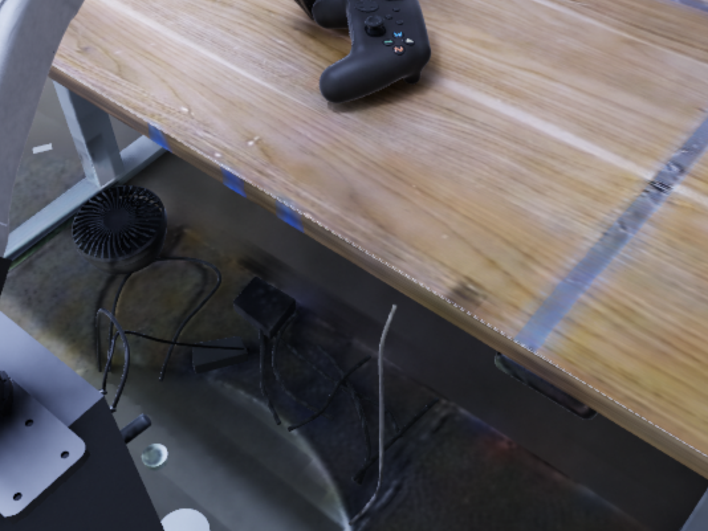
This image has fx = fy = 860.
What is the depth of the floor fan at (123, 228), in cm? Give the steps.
Physical span ≈ 20.6 cm
Edge pixels: (89, 263), (156, 196)
Span in the image = √((156 - 89)² + (263 - 196)²) = 95 px
Distance = focal length · physical span / span in the image = 860 · 20.6 / 95 = 186.5 cm
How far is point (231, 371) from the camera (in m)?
1.683
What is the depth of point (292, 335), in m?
1.731
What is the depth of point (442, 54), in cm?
86.1
